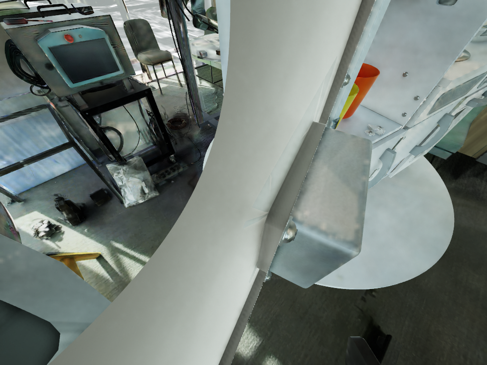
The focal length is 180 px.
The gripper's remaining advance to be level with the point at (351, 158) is 2.5 cm.
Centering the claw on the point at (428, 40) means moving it 27.8 cm to the right and 24.9 cm up.
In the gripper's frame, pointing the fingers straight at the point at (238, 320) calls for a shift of 1.3 cm to the left and 6.2 cm down.
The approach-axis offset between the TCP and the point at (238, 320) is 5.3 cm.
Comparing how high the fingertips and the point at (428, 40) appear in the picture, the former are lower.
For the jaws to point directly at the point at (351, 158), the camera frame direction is up.
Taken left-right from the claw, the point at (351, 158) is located 5.4 cm to the right.
